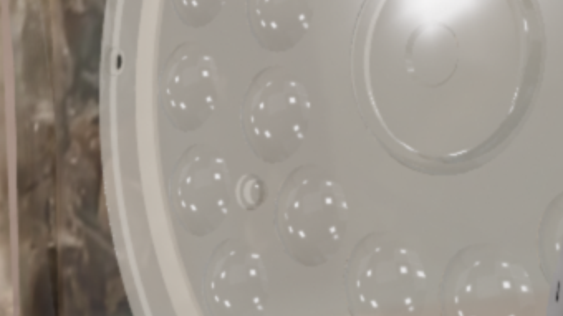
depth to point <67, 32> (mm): 303
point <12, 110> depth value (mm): 315
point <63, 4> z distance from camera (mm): 304
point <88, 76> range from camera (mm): 296
